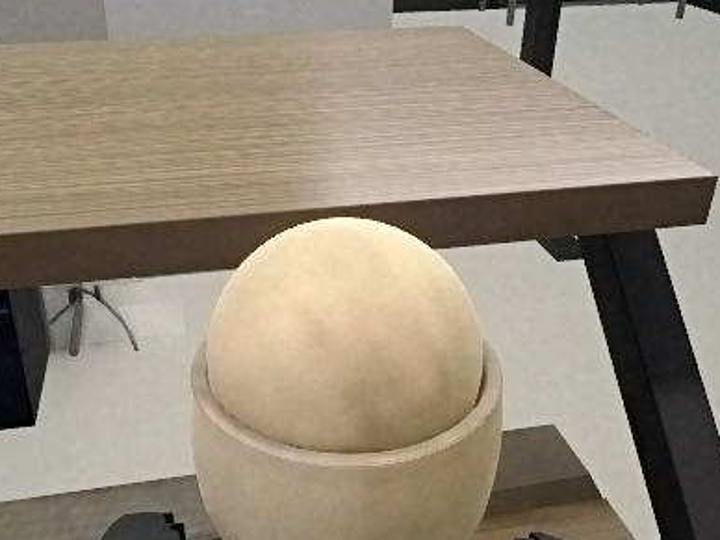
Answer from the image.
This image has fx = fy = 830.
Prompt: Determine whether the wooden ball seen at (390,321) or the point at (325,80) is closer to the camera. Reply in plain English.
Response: Out of the wooden ball seen at (390,321) and the point at (325,80), closest to the camera is the wooden ball seen at (390,321).

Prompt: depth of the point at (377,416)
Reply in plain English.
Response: The distance between the lens and the point at (377,416) is 10.7cm.

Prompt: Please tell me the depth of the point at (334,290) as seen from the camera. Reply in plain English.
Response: The estimated depth of the point at (334,290) from the camera is 10.9cm.

